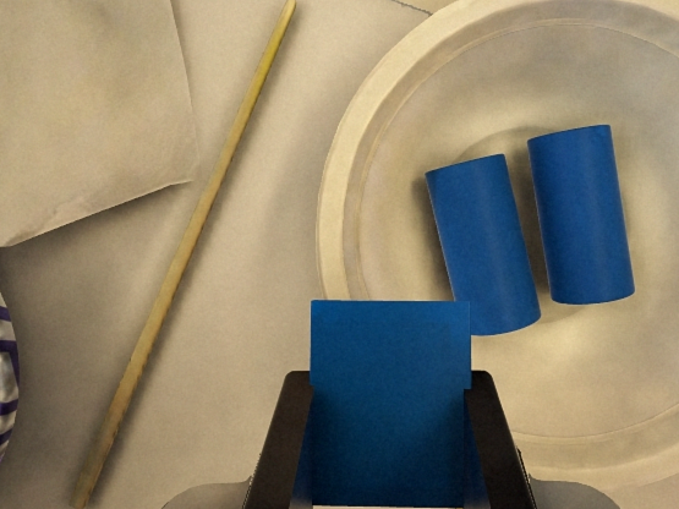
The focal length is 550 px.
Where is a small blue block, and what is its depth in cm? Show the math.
Position in the image: (361, 411)
Edges: (388, 506), (391, 301)
Size in the image = sqrt((391 - 388)**2 + (506 - 301)**2) = 205 px
True size ~ 3.6 cm
Distance = focal length * true size / size in the image = 550 * 3.6 / 205 = 9.7 cm
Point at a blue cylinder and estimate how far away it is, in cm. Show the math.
Position in the image: (595, 215)
Edges: (567, 129), (594, 303)
Size in the image = sqrt((594 - 567)**2 + (303 - 129)**2) = 176 px
True size ~ 6.0 cm
Distance = focal length * true size / size in the image = 550 * 6.0 / 176 = 18.8 cm
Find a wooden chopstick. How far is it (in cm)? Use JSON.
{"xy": [214, 182], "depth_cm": 21.5}
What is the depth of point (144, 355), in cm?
21.8
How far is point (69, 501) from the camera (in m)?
0.225
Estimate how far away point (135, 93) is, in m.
0.214
